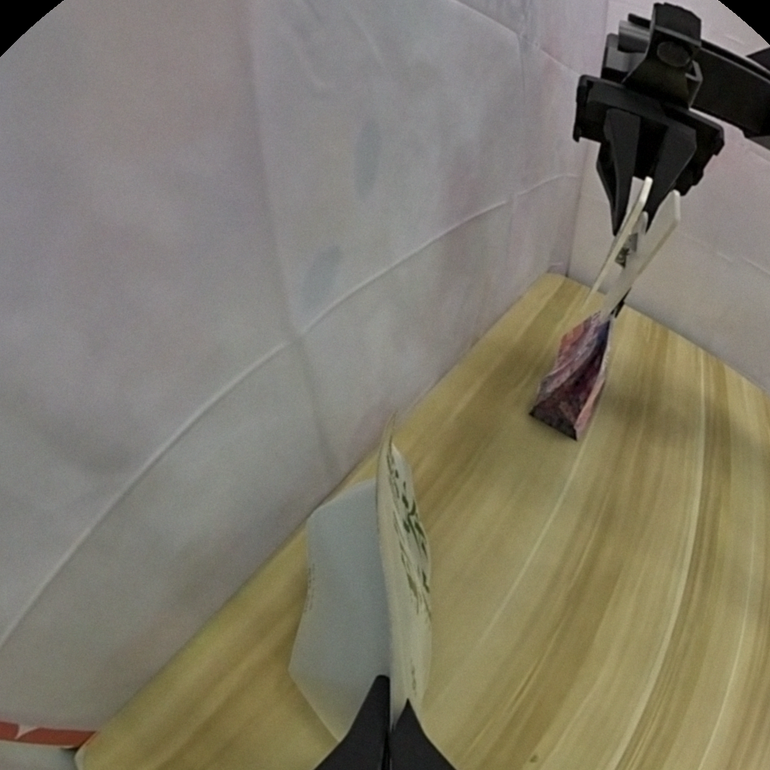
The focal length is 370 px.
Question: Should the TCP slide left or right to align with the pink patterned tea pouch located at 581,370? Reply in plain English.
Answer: From the hand's current position, the pink patterned tea pouch located at 581,370 is to the right.

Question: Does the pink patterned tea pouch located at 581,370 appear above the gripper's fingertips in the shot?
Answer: Yep.

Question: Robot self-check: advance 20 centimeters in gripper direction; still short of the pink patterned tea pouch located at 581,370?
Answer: yep

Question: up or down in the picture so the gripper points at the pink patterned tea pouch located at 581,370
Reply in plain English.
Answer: For pointing at the pink patterned tea pouch located at 581,370, the required shift in the wrist image is up.

